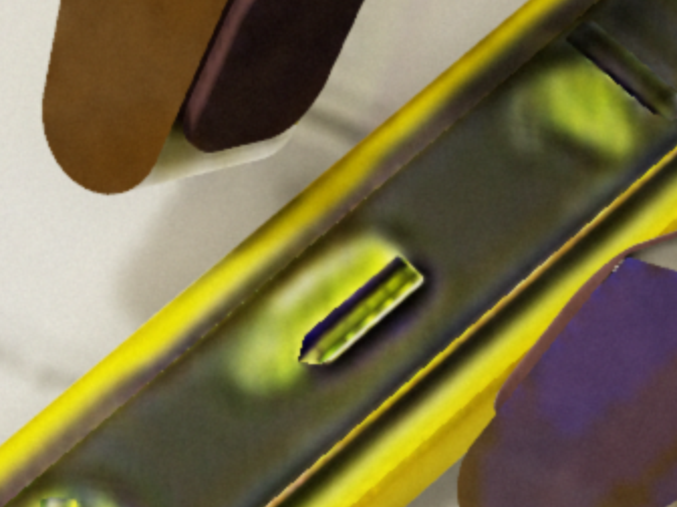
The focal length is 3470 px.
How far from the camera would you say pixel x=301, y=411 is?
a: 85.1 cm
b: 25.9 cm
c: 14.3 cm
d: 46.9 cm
d
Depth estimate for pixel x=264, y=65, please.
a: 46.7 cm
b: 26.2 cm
a
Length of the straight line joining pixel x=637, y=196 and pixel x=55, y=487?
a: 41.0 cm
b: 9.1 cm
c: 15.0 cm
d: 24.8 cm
b
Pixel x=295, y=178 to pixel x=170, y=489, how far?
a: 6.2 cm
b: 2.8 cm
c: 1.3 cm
a
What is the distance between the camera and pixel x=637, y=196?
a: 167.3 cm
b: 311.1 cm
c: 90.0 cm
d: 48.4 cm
d
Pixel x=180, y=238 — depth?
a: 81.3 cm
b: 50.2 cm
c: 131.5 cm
b
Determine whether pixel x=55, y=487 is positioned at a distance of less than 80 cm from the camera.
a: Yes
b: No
a
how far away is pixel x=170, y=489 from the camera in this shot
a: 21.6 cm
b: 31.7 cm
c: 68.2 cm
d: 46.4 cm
d
